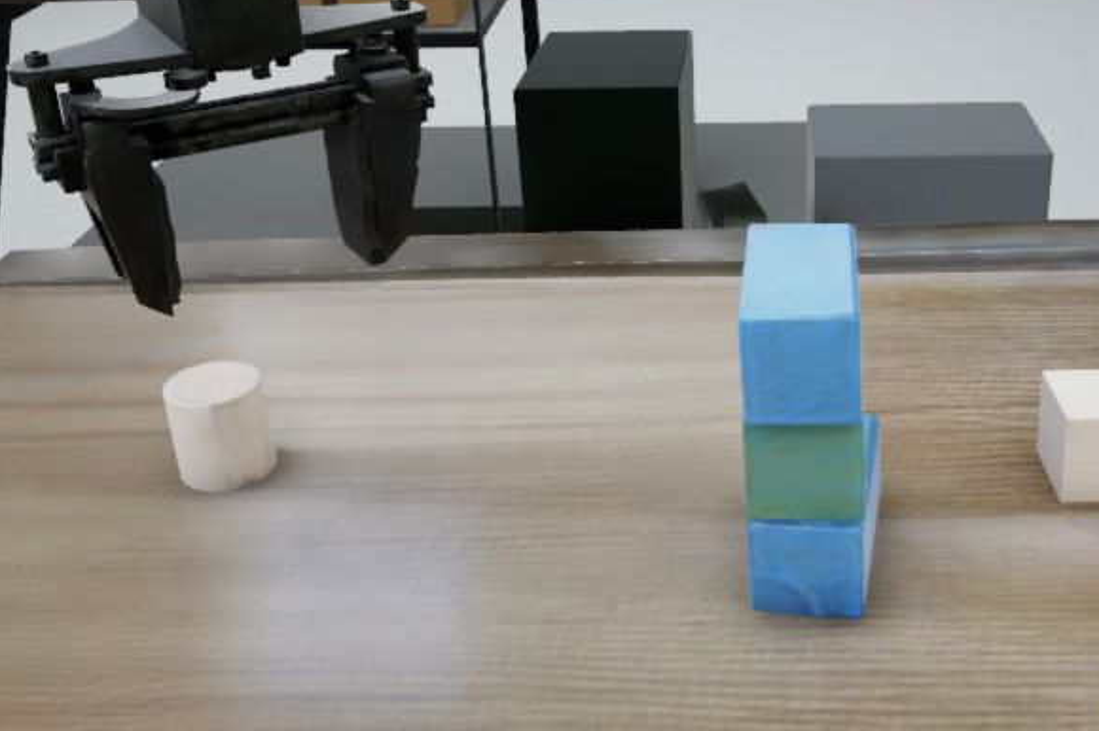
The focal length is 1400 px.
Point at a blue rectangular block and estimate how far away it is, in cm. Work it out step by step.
Position in the image: (815, 264)
Edge pixels: (737, 323), (859, 323)
Span in pixels = 859 - 737 = 122 px
True span ~ 2.9 cm
Depth = focal length * true span / span in pixels = 1400 * 2.9 / 122 = 33.3 cm
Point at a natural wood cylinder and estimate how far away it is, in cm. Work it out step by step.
Position in the image: (211, 392)
Edge pixels: (206, 361), (235, 488)
Span in pixels = sqrt((235 - 206)**2 + (488 - 361)**2) = 130 px
True span ~ 4.1 cm
Depth = focal length * true span / span in pixels = 1400 * 4.1 / 130 = 44.2 cm
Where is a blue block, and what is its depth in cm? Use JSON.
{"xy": [802, 565], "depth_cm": 36.3}
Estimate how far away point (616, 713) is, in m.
0.339
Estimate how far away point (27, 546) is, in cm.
40.5
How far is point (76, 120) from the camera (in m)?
0.332
